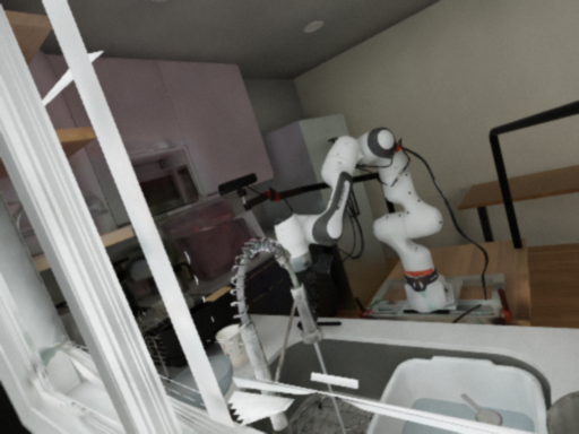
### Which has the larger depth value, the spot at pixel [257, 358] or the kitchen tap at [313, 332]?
the kitchen tap at [313, 332]

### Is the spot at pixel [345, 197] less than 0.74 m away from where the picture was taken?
nope

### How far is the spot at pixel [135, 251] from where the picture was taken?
2.29 m

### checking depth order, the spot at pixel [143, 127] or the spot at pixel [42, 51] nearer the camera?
the spot at pixel [42, 51]

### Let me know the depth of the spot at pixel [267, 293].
2.43 m

